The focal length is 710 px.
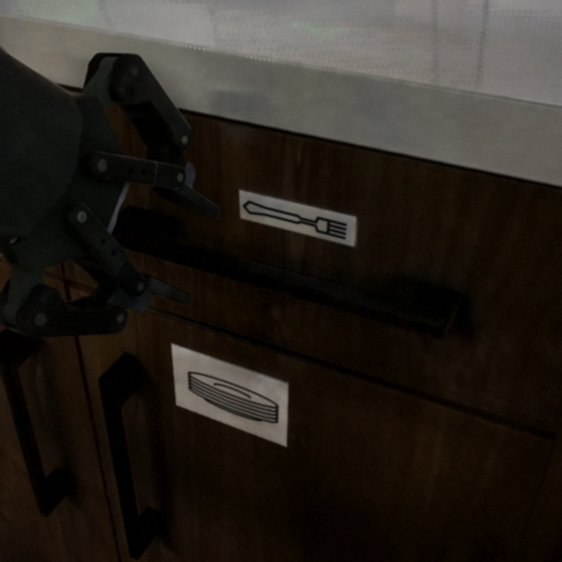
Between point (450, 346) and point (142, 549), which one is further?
point (142, 549)

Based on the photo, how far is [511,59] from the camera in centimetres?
36.8

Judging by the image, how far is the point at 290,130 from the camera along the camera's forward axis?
381 mm

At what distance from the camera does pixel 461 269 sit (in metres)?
0.383

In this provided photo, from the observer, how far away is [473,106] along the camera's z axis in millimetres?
331

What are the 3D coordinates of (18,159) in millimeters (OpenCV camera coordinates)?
(-98, -45, 266)

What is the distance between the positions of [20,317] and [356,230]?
0.604ft

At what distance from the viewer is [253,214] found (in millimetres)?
425

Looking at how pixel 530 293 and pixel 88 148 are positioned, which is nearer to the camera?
pixel 88 148

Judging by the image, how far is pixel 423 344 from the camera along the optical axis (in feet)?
1.381

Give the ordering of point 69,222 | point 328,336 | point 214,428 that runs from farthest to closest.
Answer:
point 214,428 → point 328,336 → point 69,222

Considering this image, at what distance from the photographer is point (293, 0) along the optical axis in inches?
18.15

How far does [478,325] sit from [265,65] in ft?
0.598

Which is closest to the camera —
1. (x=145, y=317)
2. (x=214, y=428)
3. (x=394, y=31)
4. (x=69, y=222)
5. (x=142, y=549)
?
(x=69, y=222)

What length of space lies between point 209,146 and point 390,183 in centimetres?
10.9

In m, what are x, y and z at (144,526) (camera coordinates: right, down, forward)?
(-0.123, 0.221, 0.642)

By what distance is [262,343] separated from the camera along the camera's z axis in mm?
486

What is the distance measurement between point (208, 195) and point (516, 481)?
0.261 metres

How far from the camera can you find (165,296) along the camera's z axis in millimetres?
383

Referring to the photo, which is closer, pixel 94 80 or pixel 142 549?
pixel 94 80

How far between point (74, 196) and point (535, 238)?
0.731ft

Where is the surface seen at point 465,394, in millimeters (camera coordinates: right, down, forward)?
(110, 68, 427)

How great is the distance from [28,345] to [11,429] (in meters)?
0.147
